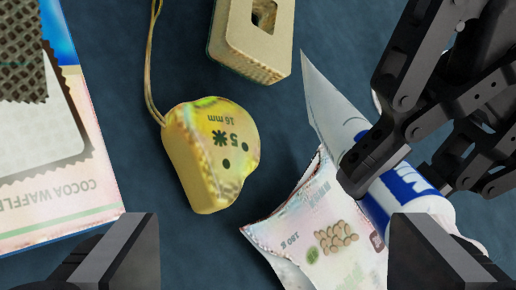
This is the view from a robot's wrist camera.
1. In the end effector's frame, what displacement reaches the spot at 137,50?
(A) 9.4 cm to the left / 4.0 cm up / 29.6 cm forward
(B) 9.4 cm to the left / 4.0 cm down / 29.6 cm forward
(C) 9.4 cm to the right / 4.0 cm down / 29.6 cm forward
(D) 9.4 cm to the right / 4.0 cm up / 29.6 cm forward
A
2. Determine if the end effector, advanced 64 cm along its pointing direction, would still be short of the yellow tape measure seen at 230,137.
(A) Yes
(B) No
B
3. Along the gripper's pointing direction, would the spot at 14,239 lie beyond a 19 cm advance?
(A) No
(B) Yes
A
4. So if I just push forward from here, do I pass within 1.6 cm of the yellow tape measure seen at 230,137?
(A) Yes
(B) No
B
5. Would the gripper have to move left or right to meet the spot at 16,117?
(A) left
(B) right
A
6. In the gripper frame, where vertically is the spot at 16,117 compared with the gripper's line of pointing? [centimetres]
0.9 cm up.
7. Is the spot at 14,239 right of the gripper or left of it?
(A) right
(B) left
B
